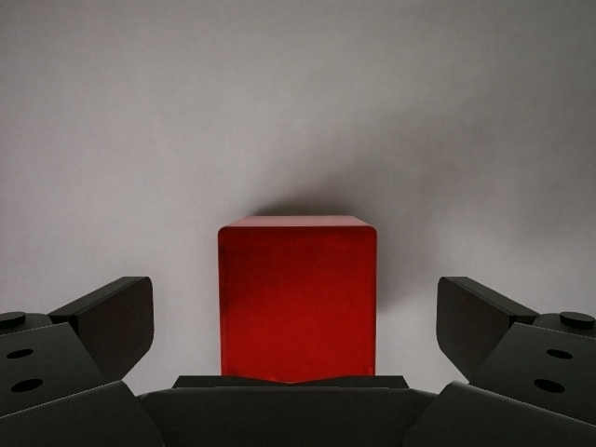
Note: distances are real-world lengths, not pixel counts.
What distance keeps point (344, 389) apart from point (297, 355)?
0.216 feet

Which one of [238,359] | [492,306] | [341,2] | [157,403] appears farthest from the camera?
[341,2]

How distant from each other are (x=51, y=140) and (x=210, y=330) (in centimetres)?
10.2

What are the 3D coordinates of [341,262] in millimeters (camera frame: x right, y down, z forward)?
(12, 11, 106)

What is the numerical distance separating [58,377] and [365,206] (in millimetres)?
128

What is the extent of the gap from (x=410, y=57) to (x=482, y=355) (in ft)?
0.377

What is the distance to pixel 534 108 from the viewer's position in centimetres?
14.8

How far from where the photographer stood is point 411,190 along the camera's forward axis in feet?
0.497

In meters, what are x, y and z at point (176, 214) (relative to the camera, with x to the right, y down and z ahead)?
(-0.050, -0.004, 0.153)

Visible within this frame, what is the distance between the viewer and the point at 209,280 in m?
0.155

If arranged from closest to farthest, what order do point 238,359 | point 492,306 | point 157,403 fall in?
1. point 157,403
2. point 492,306
3. point 238,359

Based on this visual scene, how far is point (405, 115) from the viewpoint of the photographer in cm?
14.9

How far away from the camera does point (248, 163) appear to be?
151 millimetres

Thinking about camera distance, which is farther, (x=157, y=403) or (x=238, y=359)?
(x=238, y=359)

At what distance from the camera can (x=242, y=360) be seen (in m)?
0.109

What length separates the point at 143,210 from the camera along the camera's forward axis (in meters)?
0.153

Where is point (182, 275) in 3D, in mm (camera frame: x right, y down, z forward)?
(-48, 22, 155)

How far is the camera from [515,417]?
2.6 cm

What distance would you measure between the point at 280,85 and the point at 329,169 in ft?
0.127

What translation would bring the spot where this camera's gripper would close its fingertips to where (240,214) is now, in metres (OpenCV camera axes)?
(-0.023, -0.029, 0.036)

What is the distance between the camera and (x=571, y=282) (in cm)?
15.5

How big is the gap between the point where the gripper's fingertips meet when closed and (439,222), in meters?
0.074

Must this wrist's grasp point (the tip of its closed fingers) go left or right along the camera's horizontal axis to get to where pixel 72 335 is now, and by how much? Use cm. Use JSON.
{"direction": "left", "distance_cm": 2.8}

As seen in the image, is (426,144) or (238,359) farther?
(426,144)

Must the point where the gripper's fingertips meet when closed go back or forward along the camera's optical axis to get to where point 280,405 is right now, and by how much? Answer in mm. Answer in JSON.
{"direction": "back", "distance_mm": 75}

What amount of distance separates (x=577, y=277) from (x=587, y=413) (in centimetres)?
15.5

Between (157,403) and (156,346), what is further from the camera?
(156,346)
